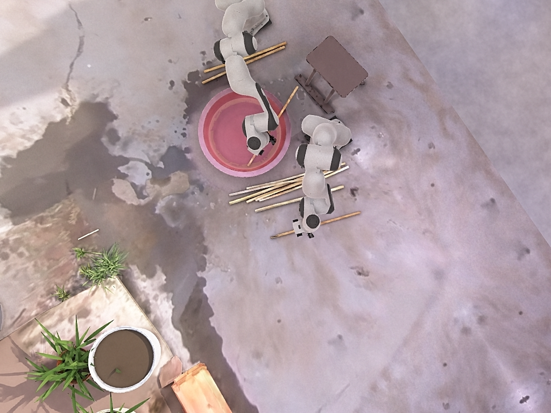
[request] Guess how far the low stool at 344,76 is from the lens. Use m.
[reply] 4.35 m
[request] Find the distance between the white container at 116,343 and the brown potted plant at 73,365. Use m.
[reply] 0.23 m
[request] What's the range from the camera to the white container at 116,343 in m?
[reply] 4.05 m
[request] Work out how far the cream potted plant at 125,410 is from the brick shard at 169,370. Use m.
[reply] 0.30 m
